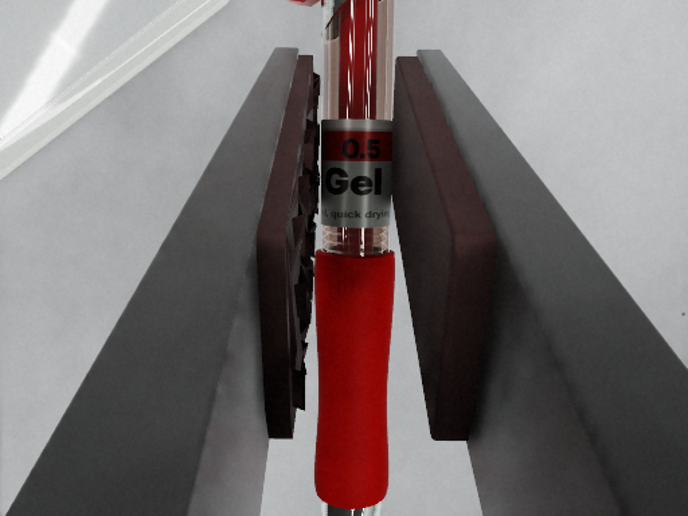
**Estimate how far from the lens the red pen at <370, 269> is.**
~9.1 cm

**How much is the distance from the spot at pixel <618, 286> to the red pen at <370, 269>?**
~5.4 cm

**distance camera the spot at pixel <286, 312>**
~4.7 cm

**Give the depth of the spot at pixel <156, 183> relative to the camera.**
~15.5 cm

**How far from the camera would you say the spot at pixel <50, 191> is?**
~15.6 cm

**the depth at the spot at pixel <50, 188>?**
~15.6 cm

